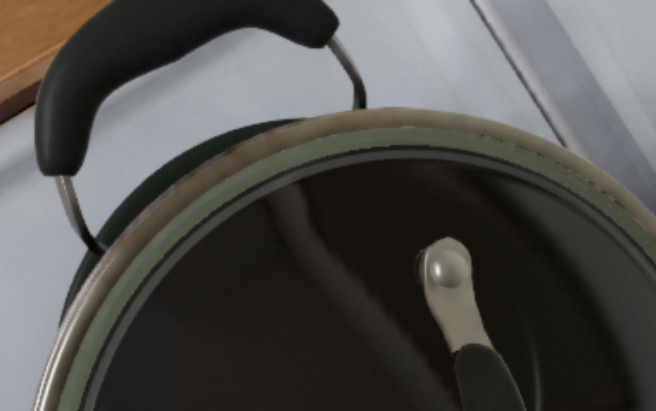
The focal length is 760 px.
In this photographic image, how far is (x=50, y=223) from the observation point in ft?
0.90

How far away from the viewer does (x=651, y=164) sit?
1.008 feet

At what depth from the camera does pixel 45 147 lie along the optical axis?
0.17m

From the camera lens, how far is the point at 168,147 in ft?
0.93

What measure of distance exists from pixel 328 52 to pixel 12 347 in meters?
0.16

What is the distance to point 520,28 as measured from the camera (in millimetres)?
311

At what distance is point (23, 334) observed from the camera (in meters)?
0.27

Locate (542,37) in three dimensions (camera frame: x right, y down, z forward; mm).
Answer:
(84, -67, 310)

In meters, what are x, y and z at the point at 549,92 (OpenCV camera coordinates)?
(0.088, -0.045, 0.313)

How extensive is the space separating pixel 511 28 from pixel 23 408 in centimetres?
23.7

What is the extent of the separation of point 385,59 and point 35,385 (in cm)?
18.3

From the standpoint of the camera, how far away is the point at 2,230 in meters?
0.27

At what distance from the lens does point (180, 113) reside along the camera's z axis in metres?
0.29

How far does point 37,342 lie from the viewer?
0.27m

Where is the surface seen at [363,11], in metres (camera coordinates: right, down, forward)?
(0.014, -0.077, 0.304)
